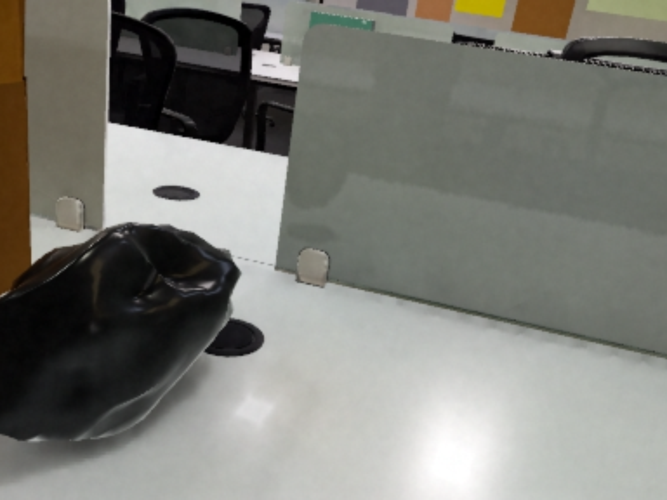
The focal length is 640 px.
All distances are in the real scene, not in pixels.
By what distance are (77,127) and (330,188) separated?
33.7 centimetres

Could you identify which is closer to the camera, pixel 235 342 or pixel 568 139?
pixel 235 342

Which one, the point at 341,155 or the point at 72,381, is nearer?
the point at 72,381

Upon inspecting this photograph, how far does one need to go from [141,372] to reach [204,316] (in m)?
0.07

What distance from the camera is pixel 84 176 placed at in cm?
82.9

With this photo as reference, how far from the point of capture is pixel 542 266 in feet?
2.43

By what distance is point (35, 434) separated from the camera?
42.6 centimetres

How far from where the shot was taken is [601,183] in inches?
27.46

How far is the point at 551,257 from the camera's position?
73.5 cm

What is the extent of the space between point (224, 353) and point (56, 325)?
22.0 cm

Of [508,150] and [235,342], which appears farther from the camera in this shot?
[508,150]

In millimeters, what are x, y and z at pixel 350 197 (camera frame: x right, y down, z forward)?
(20, -63, 762)

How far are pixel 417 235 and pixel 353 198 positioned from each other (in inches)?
3.44

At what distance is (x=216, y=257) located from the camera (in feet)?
1.82

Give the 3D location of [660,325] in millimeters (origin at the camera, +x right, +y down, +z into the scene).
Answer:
(370, 85, 734)

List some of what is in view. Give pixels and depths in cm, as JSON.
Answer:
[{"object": "frosted glass divider", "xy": [601, 160], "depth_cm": 69.0}]

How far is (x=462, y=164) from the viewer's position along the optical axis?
0.72 metres

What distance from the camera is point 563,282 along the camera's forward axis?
0.74m
